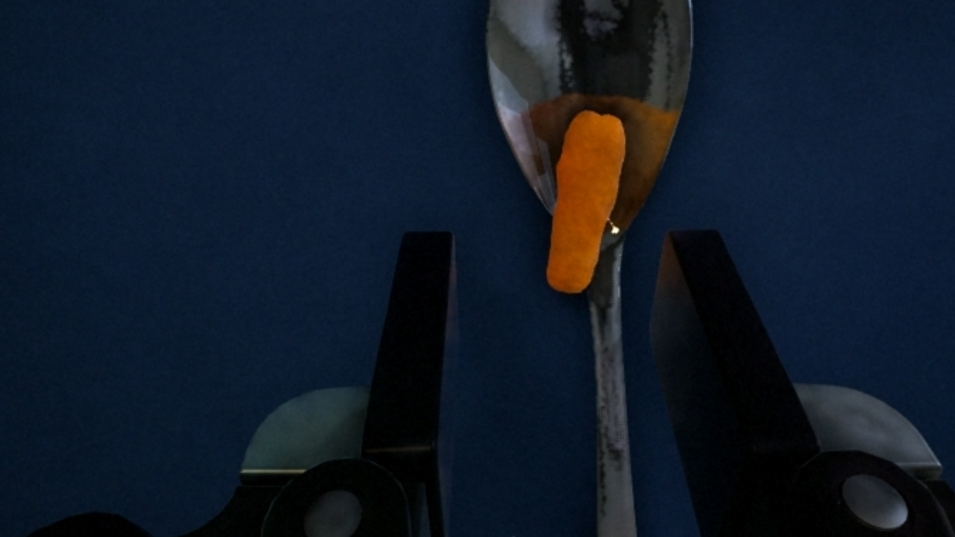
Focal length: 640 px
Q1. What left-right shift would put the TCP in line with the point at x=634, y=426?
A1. right by 0.020 m

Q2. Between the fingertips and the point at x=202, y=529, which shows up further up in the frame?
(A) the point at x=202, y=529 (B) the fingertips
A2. B

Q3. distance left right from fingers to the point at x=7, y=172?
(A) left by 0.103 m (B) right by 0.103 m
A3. A

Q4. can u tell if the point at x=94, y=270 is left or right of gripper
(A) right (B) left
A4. B

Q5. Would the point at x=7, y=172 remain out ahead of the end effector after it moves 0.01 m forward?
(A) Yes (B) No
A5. A

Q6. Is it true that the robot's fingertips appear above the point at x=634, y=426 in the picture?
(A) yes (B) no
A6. A

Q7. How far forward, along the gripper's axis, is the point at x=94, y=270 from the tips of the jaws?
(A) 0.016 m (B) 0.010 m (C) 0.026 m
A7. C

